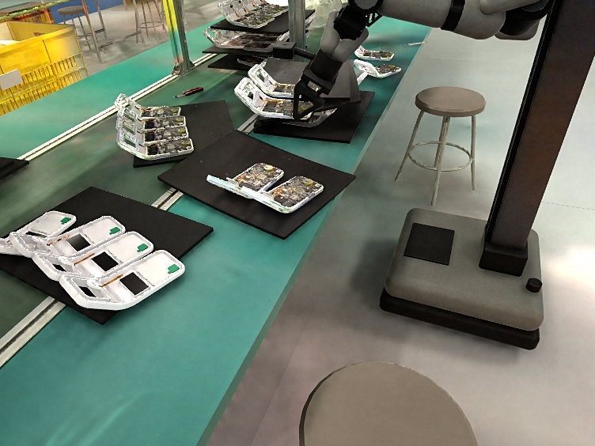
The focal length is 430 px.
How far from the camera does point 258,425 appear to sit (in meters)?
1.238

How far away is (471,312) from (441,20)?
0.915m

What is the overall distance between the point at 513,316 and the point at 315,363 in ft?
2.031

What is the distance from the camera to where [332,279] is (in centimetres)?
170.6

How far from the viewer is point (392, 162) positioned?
244.1cm

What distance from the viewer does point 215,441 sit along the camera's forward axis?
1.201 meters

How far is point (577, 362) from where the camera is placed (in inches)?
54.68

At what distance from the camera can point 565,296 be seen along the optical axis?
1.609 metres

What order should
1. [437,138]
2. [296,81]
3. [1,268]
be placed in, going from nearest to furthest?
[1,268] < [296,81] < [437,138]

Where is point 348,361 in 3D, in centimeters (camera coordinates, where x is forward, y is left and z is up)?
(140.3, -16.3, -44.6)

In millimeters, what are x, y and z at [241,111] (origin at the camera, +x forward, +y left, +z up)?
(1241, 162, 324)

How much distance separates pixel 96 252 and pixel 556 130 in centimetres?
114.8

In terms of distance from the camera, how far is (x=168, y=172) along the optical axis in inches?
36.45

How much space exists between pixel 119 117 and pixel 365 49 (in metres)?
0.991

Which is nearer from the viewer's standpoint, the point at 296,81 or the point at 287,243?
the point at 287,243

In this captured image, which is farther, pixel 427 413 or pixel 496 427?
pixel 496 427

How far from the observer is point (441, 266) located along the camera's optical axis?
1472mm
